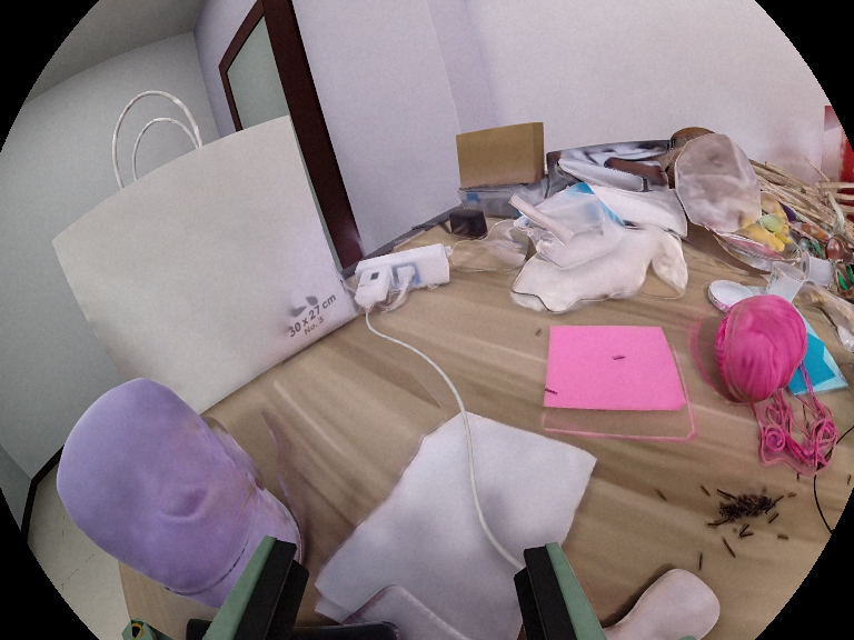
In the approach direction, what's the distance between the fingertips and the pink paper sheet @ (608, 352) in m?
Answer:
0.16 meters
How far does the arm still need to advance before the fingertips are even with the white paper bag @ (217, 256) in m?
Answer:
0.21 meters
Give me the in-plane correction for aiming the gripper at the white plastic bags @ (601, 242). (in m)
Answer:
right 0.21 meters / up 0.11 meters
Is the tool tip closer to the surface at (290, 301) or the surface at (508, 493)?
Answer:
the surface at (508, 493)
For alignment with the pink paper sheet @ (608, 352), would you move the gripper left or right?
Answer:
right
What move do the gripper fingers need, in their own frame, to reach the surface at (140, 232) in m?
Answer:
left 0.28 meters / up 0.14 meters / forward 0.16 meters
you need to point at the white paper bag @ (217, 256) - up or down in your camera picture?
Answer:
up
